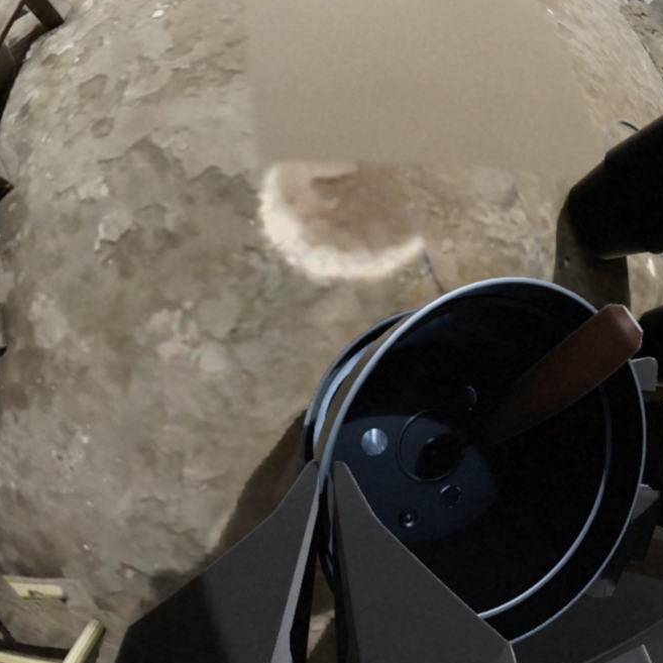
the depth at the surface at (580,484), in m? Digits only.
0.135
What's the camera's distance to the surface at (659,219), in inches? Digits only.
9.7
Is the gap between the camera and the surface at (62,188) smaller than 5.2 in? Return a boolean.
False
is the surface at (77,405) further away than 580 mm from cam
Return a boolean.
False
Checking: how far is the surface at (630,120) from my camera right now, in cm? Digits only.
42.3
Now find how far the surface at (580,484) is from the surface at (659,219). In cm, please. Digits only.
30.6
